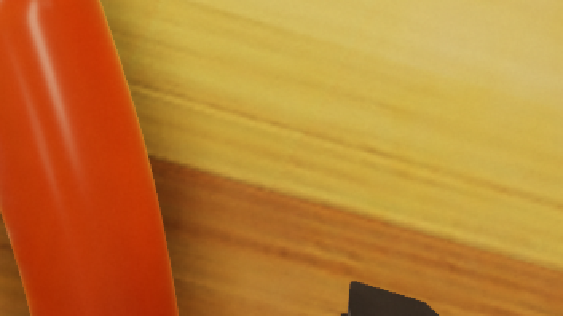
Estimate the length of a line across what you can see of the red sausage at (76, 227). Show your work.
Physical size ≈ 2.7 cm
Opposite edges: (11, 244), (159, 206)
Apparent size = √((159 − 11)² + (244 − 206)²) = 153 px
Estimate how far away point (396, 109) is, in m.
0.182
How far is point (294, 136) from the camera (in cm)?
18.4
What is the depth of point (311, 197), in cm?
18.9
